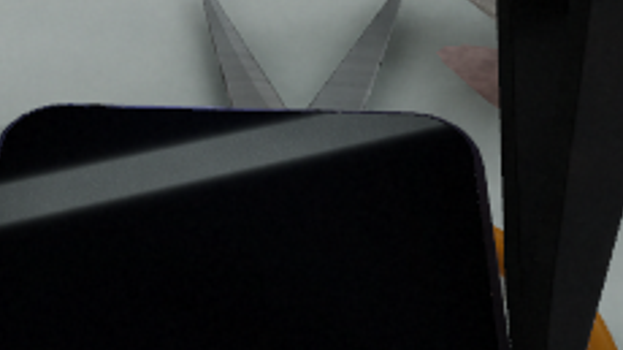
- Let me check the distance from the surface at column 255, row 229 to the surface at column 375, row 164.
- 2.3 cm
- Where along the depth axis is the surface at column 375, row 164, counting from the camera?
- About 18.1 cm from the camera.
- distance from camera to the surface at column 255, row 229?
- It's about 17.1 cm away.
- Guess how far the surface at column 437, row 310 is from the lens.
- About 16.3 cm from the camera.
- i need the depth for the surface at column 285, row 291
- I'd estimate 16.4 cm.
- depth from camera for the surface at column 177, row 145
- I'd estimate 18.3 cm.
